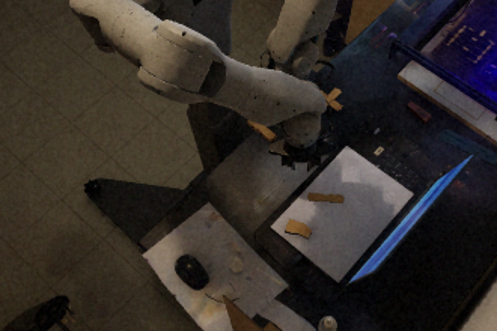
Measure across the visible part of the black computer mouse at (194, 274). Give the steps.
Real span ≈ 9.0 cm
Edges: (178, 258), (205, 285)
Apparent span = √((205 − 178)² + (285 − 258)²) = 38 px
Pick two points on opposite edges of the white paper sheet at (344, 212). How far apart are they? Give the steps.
Real span ≈ 21.1 cm
Edges: (310, 183), (375, 239)
Apparent span = √((375 − 310)² + (239 − 183)²) = 86 px
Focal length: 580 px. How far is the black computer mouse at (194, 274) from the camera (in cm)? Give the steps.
Distance from the camera = focal length × real span ÷ apparent span = 580 × 9.0 ÷ 38 = 137.4 cm
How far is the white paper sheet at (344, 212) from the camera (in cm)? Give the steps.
Distance from the camera = focal length × real span ÷ apparent span = 580 × 21.1 ÷ 86 = 142.3 cm
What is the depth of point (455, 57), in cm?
164.4
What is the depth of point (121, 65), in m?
2.589
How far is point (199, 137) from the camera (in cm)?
182.8
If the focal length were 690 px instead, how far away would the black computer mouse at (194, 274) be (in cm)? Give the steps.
Distance from the camera = focal length × real span ÷ apparent span = 690 × 9.0 ÷ 38 = 163.4 cm
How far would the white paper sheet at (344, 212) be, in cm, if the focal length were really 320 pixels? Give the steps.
Distance from the camera = focal length × real span ÷ apparent span = 320 × 21.1 ÷ 86 = 78.5 cm
